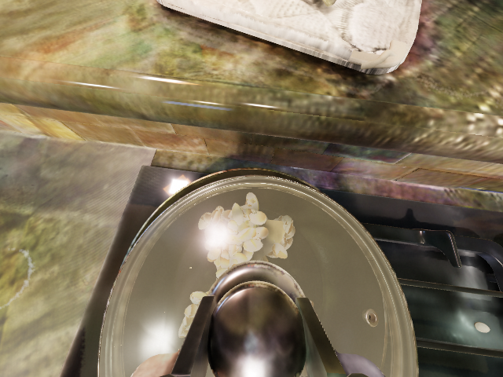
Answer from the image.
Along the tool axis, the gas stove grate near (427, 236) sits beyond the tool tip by 13.0 centimetres.
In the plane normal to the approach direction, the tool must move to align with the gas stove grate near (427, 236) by 21.4 centimetres right and 0.0 centimetres up.
